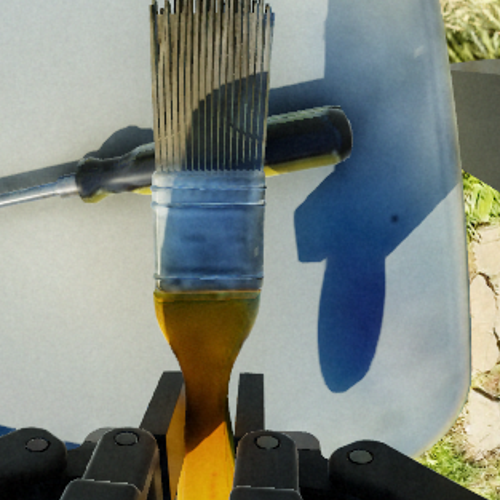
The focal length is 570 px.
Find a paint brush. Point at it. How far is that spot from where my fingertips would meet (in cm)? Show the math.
Where the fingertips would meet: pixel (214, 404), depth ~ 15.2 cm
Paint brush: pixel (222, 257), depth ~ 13.1 cm
Forward = object depth - fingertip depth = 13.1 - 15.2 = -2.1 cm
Right of the fingertips ~ 0.5 cm
Down from the fingertips ~ -4.5 cm
Distance = sqrt(forward**2 + right**2 + down**2) = sqrt((-2.1)**2 + 0.5**2 + (-4.5)**2) = 5.0 cm
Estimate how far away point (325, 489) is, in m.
0.10
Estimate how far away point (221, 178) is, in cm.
12.7
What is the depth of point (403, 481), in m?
0.09
